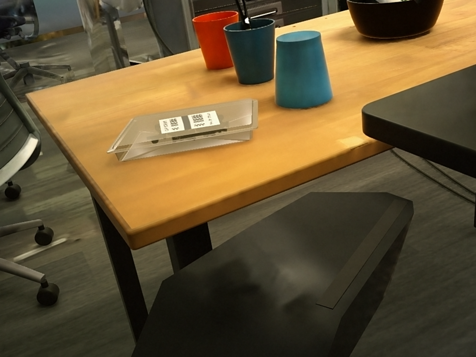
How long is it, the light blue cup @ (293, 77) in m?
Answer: The object referred to as the light blue cup @ (293, 77) is roughly 0.102 m long.
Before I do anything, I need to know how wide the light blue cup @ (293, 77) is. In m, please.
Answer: The real width of the light blue cup @ (293, 77) is roughly 0.066 m.
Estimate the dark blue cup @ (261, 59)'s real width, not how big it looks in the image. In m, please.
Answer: Edge to edge, the dark blue cup @ (261, 59) spans 0.066 m.
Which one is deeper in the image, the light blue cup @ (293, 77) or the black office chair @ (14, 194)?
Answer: In this photo, of the black office chair @ (14, 194) and the light blue cup @ (293, 77), the more distant one is the black office chair.
